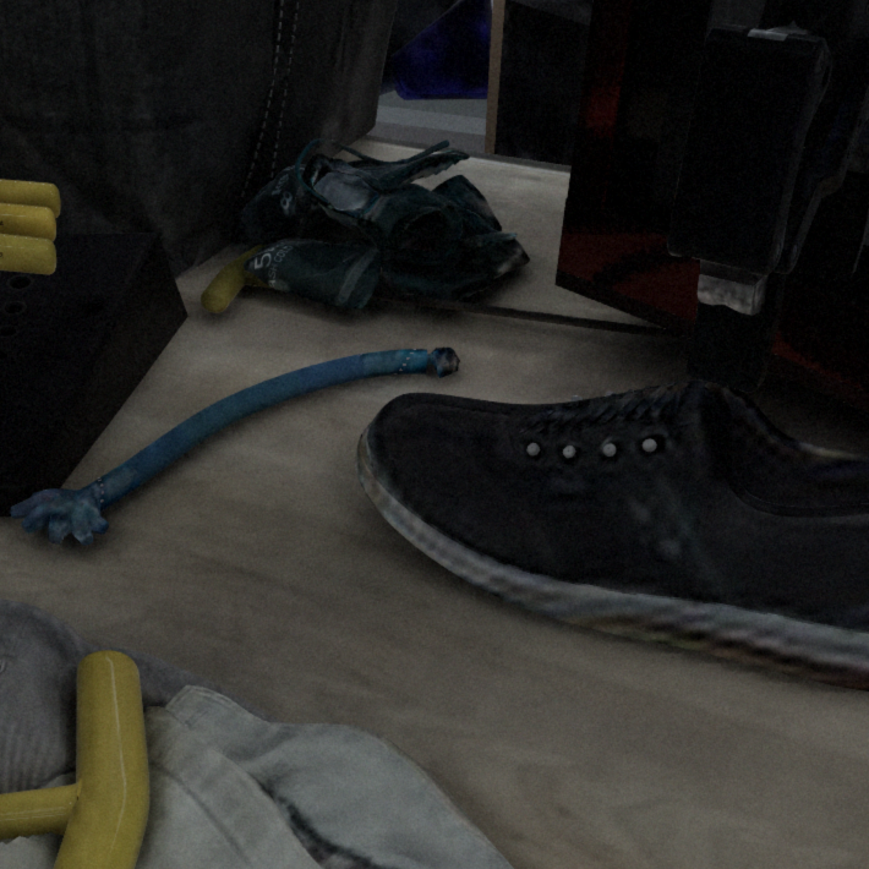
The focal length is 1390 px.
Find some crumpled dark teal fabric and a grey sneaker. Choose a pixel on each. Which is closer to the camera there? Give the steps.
Crumpled dark teal fabric: pixel (468, 238), depth ~ 74.2 cm
Grey sneaker: pixel (643, 475), depth ~ 48.8 cm
Depths: 48.8 < 74.2
Closer: grey sneaker
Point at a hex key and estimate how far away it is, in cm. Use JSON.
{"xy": [6, 255], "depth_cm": 53.9}
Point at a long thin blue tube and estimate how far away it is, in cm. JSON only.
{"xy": [86, 508], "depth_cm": 56.1}
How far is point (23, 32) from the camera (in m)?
0.713
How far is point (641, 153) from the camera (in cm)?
63.0
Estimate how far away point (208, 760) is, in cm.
40.9
